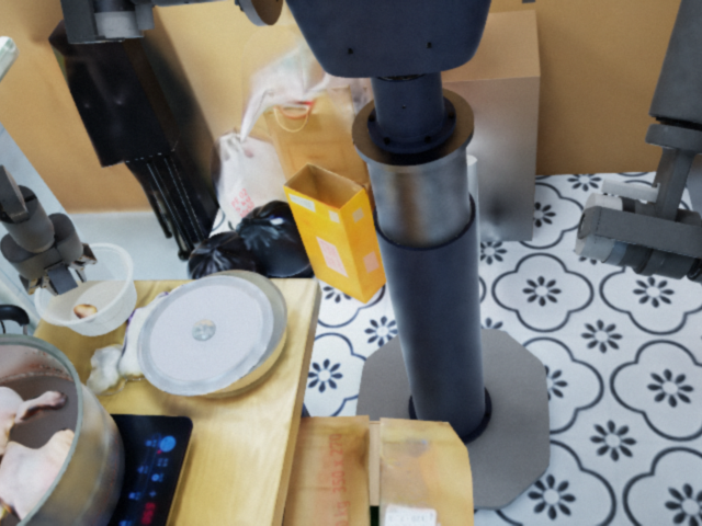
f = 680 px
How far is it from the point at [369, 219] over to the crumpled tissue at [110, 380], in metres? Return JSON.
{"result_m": 0.94}
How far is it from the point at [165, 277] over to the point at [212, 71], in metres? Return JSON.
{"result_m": 0.77}
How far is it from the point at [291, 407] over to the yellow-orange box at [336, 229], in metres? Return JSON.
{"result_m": 0.86}
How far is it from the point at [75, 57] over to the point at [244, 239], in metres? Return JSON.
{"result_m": 0.68}
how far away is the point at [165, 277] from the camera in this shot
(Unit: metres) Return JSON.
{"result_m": 2.43}
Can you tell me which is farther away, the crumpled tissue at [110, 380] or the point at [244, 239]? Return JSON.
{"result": "point at [244, 239]"}
